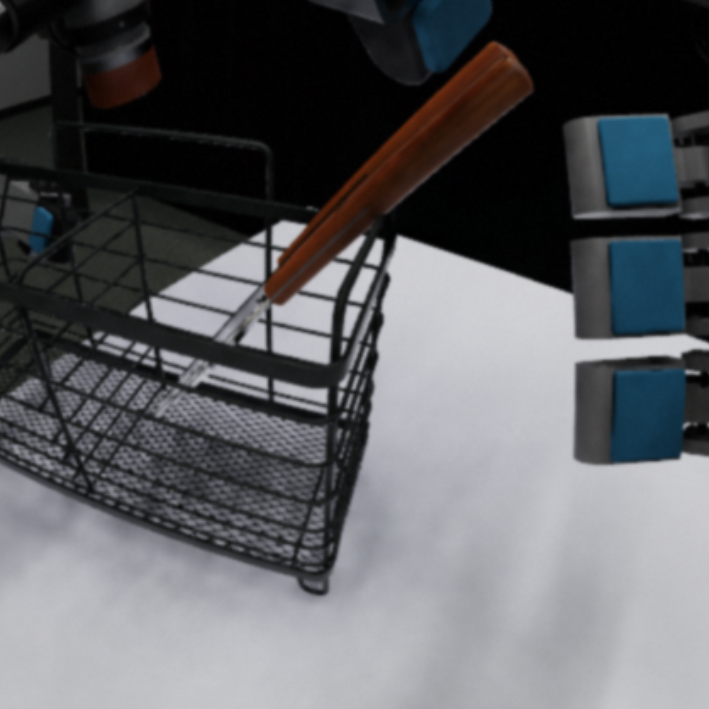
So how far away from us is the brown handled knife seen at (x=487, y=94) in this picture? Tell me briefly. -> The depth of the brown handled knife seen at (x=487, y=94) is 11.5 centimetres.
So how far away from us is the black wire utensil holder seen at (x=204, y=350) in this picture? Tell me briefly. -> The depth of the black wire utensil holder seen at (x=204, y=350) is 11.9 centimetres.
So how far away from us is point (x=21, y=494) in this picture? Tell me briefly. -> The depth of point (x=21, y=494) is 21.7 centimetres.
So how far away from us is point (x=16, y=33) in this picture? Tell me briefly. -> The depth of point (x=16, y=33) is 24.6 centimetres.
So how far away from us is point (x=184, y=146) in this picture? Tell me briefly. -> The depth of point (x=184, y=146) is 153.1 centimetres.
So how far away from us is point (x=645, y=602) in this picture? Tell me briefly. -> The depth of point (x=645, y=602) is 19.4 centimetres.
